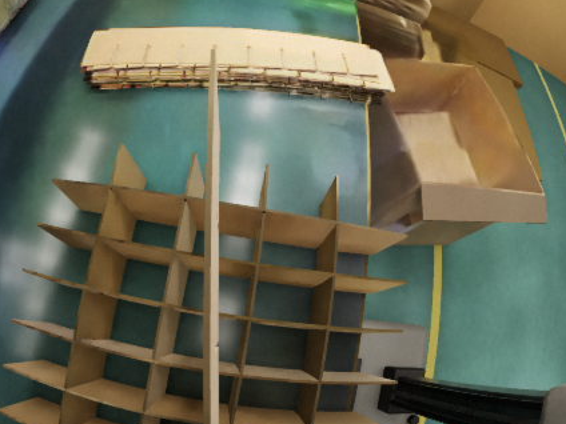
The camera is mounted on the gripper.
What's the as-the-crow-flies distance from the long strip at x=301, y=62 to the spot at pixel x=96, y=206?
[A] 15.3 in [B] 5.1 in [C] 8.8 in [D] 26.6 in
A
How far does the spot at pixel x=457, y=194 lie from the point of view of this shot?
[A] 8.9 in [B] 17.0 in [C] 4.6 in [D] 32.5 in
D
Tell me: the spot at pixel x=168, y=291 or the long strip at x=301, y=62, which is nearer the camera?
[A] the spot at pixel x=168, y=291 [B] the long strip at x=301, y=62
A
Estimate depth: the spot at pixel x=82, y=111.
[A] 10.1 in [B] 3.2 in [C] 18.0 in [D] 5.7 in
C
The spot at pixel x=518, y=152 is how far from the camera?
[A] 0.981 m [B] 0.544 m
A
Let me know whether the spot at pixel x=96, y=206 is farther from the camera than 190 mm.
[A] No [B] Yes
B
